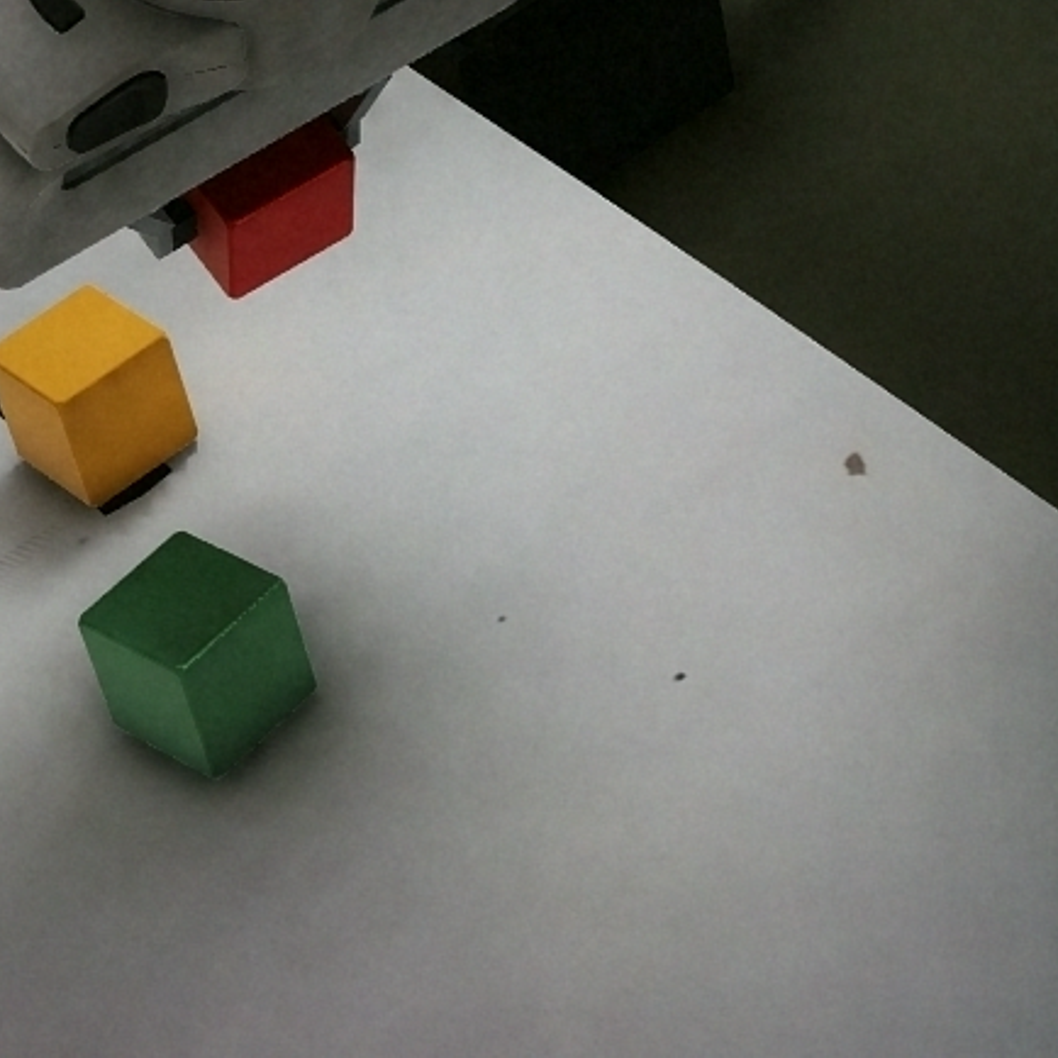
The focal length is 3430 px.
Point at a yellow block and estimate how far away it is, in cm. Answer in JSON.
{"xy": [86, 391], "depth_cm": 112.6}
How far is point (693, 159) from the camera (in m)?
1.510
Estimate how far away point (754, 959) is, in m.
0.940
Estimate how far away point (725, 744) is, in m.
1.002
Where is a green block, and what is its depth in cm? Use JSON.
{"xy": [152, 652], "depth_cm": 102.1}
